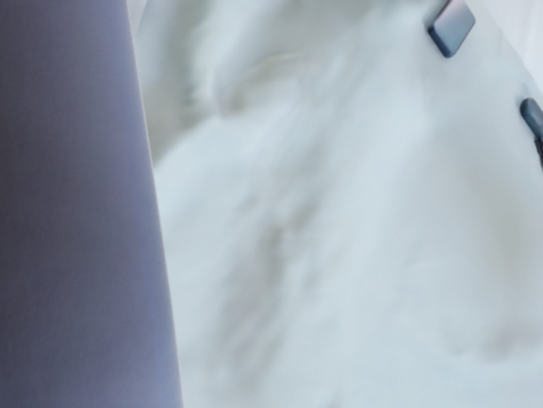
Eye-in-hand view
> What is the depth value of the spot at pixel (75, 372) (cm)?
6.7 cm
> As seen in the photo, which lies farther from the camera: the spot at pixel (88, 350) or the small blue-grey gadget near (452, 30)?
the small blue-grey gadget near (452, 30)
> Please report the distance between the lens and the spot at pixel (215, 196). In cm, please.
39.8 cm
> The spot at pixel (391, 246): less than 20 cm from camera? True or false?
false
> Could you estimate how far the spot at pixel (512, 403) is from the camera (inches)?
23.4 in
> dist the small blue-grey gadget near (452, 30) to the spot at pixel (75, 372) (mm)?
709 mm
